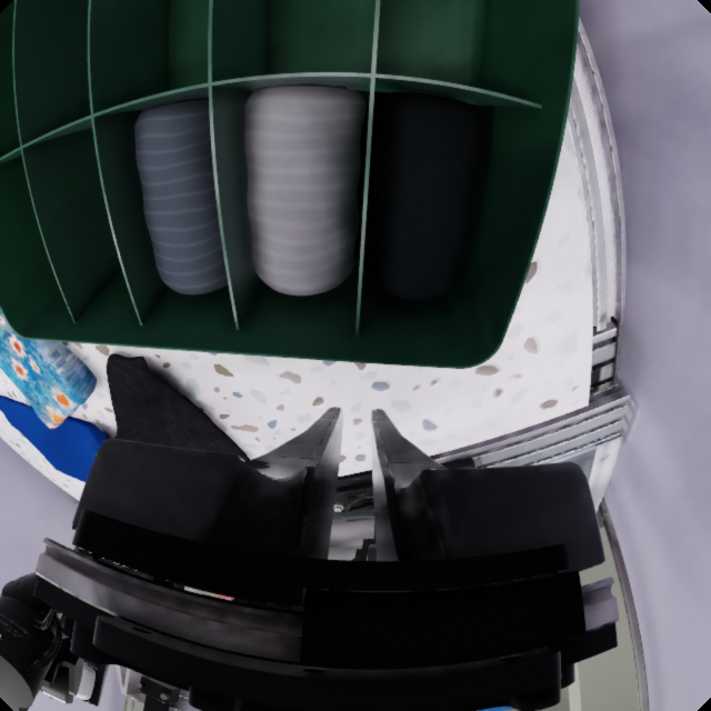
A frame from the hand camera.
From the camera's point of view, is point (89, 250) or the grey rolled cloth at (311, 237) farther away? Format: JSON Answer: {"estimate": "point (89, 250)"}
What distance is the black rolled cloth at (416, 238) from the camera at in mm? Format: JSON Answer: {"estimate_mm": 143}
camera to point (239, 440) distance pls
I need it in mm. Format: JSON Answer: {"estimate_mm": 356}
